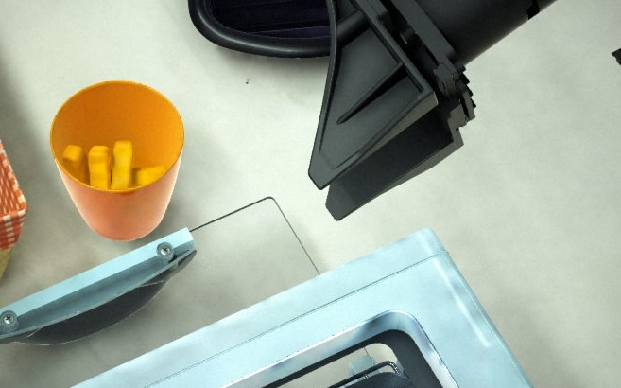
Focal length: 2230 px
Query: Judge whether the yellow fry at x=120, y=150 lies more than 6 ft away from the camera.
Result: no
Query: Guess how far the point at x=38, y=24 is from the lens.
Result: 4.7 ft
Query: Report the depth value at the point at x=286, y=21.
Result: 4.7 ft
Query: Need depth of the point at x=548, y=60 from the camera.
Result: 4.7 ft
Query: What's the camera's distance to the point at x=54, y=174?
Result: 4.5 ft
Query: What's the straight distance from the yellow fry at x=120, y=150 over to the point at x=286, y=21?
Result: 0.5 ft
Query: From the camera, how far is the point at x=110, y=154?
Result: 4.4 ft
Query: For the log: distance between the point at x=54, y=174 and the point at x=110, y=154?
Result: 0.2 ft
